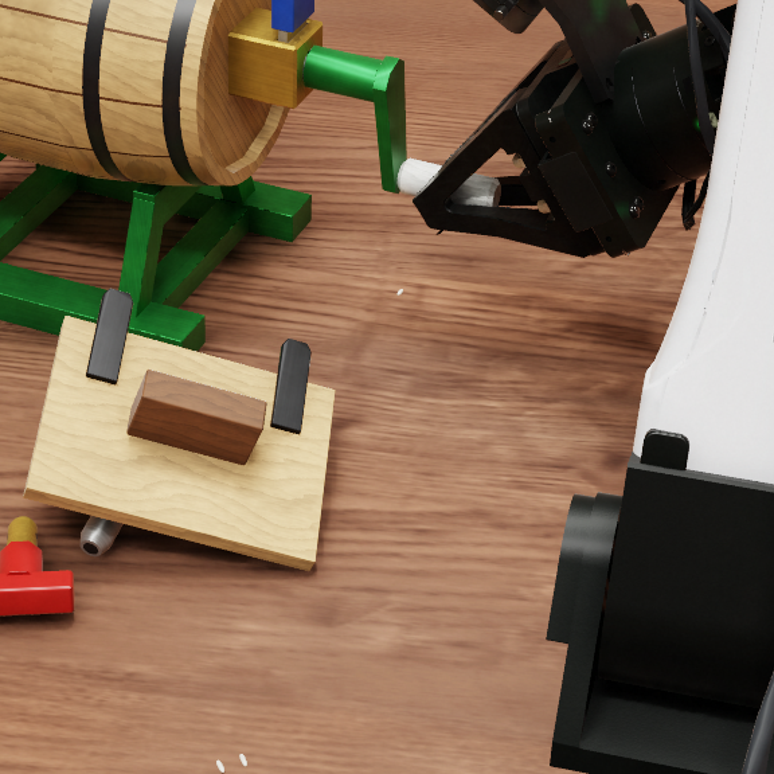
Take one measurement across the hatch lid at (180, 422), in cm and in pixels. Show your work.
Real size ~ 10.8 cm
Edge pixels: (48, 388), (327, 460)
Apparent size = sqrt((327 - 48)**2 + (460 - 388)**2) = 288 px
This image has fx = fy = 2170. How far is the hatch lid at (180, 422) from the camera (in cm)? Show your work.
Distance from the camera = focal length * real size / apparent size = 2170 * 10.8 / 288 = 81.4 cm
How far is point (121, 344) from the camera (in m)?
0.819
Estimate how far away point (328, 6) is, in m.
1.196
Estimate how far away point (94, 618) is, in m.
0.773
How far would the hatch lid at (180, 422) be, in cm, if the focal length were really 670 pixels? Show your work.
Distance from the camera = focal length * real size / apparent size = 670 * 10.8 / 288 = 25.1 cm
